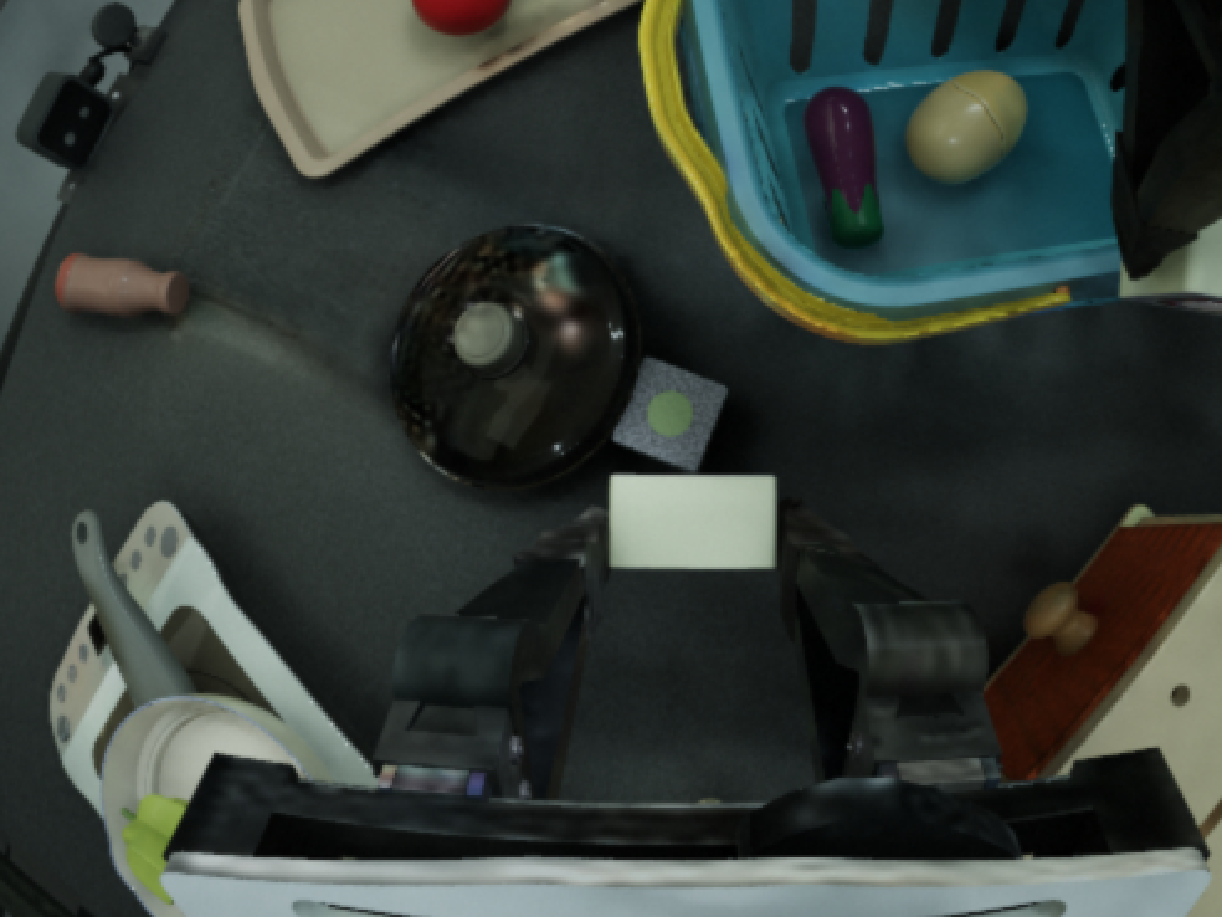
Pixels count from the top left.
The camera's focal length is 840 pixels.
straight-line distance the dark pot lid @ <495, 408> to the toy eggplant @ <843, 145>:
7 inches
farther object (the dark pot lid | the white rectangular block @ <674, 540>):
the dark pot lid
